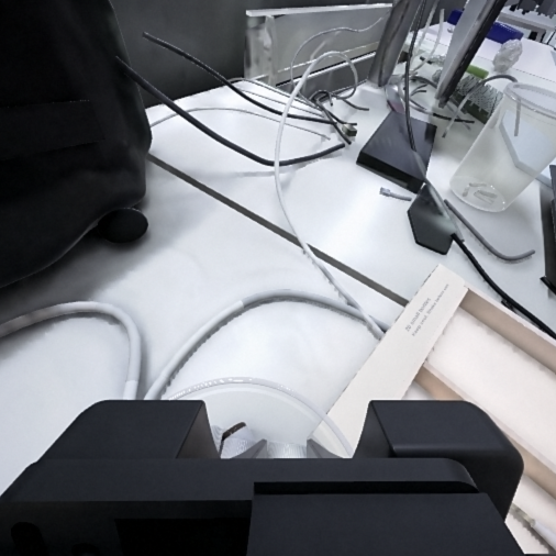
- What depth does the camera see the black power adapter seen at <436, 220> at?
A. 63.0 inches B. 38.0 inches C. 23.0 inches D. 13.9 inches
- D.
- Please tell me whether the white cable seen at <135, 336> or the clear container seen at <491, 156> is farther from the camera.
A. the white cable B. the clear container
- B.
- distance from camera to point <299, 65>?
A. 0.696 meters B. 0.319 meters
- A.
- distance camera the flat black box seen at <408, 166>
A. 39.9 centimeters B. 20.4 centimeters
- A.
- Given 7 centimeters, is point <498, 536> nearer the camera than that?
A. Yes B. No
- A.
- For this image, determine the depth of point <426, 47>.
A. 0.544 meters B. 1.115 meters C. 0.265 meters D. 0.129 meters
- B.
